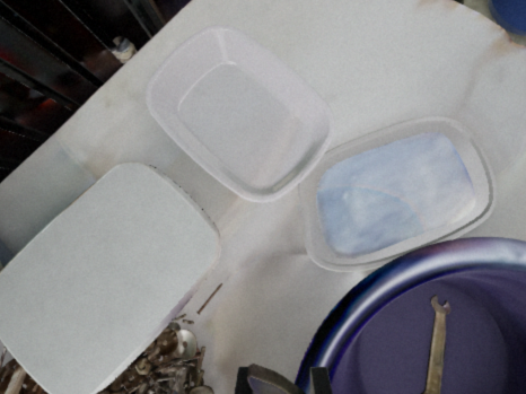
<question>hmm, the small spanner at pixel (437, 351)... left of my hand or right?</question>
<answer>right</answer>
<question>Does the white plastic lid at pixel (141, 255) appear on the left or right relative to the tool tip?</question>
<answer>left</answer>
<question>Report the depth value at the small spanner at pixel (437, 351). Measure in inches. Number only.</question>
<answer>13.4</answer>
<question>From the tips of the fingers, how far forward along the approach axis is the white plastic lid at pixel (141, 255) (inches)? Number only.</question>
<answer>6.4</answer>
